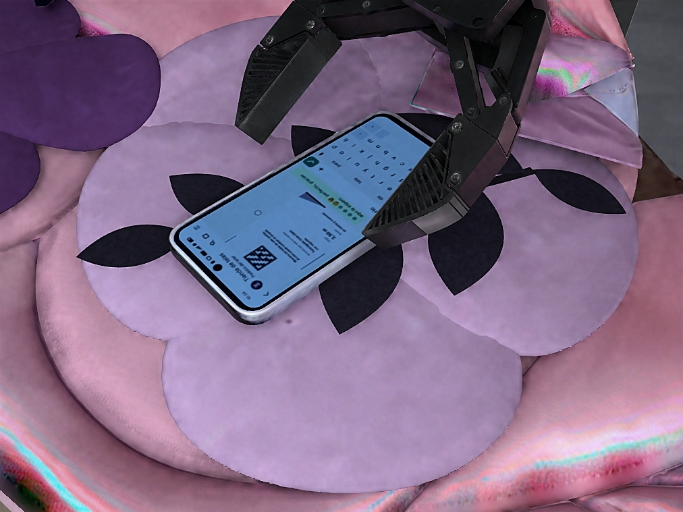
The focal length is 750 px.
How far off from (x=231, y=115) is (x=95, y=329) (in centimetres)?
17.0

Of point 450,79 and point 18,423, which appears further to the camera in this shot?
point 450,79

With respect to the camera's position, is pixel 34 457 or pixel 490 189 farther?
pixel 490 189

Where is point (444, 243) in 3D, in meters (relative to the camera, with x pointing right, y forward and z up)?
(0.055, 0.402, 0.007)

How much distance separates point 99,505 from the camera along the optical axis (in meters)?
0.310

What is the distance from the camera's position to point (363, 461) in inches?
12.78

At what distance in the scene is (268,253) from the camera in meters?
0.389

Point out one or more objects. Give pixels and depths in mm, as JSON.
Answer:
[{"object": "smartphone", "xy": [293, 250], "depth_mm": 391}]

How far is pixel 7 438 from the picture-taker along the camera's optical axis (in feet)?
1.081

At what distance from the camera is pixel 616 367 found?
35.0 cm

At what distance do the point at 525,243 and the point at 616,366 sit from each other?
0.276ft

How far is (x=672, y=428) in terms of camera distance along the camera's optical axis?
33.6 cm

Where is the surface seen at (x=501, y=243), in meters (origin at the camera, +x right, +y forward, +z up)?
(0.085, 0.402, 0.006)

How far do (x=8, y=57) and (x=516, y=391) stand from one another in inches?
15.39

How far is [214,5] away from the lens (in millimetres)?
537

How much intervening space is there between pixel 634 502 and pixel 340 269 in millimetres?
173

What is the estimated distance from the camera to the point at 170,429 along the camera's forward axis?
1.114ft

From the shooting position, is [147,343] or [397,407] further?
[147,343]
